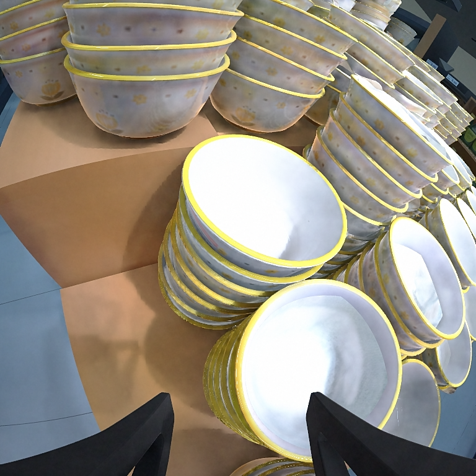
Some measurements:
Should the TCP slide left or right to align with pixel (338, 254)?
right
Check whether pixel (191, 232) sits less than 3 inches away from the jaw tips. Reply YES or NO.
NO
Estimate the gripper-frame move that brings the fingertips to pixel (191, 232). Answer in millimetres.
left: 28, up: 52, forward: 79
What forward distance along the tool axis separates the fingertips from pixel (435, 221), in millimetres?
153
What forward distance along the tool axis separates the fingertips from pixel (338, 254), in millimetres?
165
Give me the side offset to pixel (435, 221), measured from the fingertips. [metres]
right: 0.224
